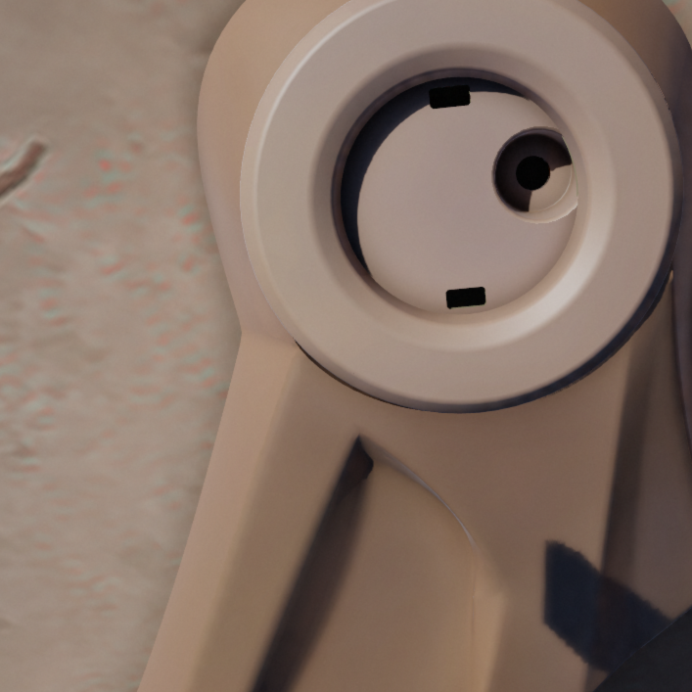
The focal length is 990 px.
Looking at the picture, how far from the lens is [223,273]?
0.786 ft

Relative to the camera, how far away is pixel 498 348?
0.193m

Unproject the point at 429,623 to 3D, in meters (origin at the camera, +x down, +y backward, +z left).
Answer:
(0.063, -0.230, -0.019)

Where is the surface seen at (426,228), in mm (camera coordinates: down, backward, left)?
(-24, -198, -16)

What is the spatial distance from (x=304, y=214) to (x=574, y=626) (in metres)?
0.108

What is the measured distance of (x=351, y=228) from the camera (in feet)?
0.652

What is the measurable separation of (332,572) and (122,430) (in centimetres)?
6.9

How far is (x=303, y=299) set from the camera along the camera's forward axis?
0.635 ft

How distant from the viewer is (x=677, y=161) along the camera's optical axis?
0.186 m

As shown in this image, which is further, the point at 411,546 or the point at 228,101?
the point at 411,546

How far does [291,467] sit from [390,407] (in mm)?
25

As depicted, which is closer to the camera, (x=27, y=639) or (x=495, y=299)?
(x=495, y=299)

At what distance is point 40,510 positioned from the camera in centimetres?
26.6

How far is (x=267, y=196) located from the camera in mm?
190

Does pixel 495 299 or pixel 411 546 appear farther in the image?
pixel 411 546

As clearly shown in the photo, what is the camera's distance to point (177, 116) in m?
0.225

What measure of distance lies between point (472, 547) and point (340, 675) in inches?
1.93
